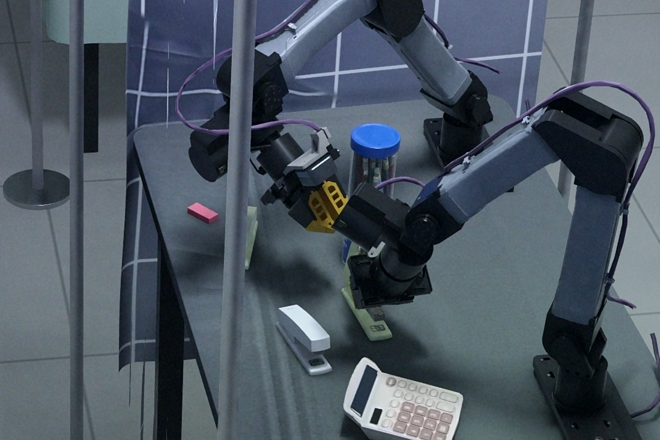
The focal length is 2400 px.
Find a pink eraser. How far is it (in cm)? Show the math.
Pixel: (199, 213)
Endpoints: (189, 206), (216, 220)
Size in pixels = sqrt((216 - 189)**2 + (220 - 206)**2) = 30 px
Actual size ~ 4.5 cm
Depth = focal length * actual size / size in pixels = 2400 * 4.5 / 30 = 360.0 cm
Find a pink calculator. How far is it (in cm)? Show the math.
Pixel: (389, 412)
Endpoints: (346, 390), (455, 431)
Size in pixels = sqrt((455 - 346)**2 + (431 - 390)**2) = 116 px
Actual size ~ 14.7 cm
Depth = focal length * actual size / size in pixels = 2400 * 14.7 / 116 = 304.1 cm
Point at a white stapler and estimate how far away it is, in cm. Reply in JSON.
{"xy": [305, 330], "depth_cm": 312.0}
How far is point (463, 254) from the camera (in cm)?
338.8
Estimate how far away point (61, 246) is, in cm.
467.0
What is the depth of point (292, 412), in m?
3.050
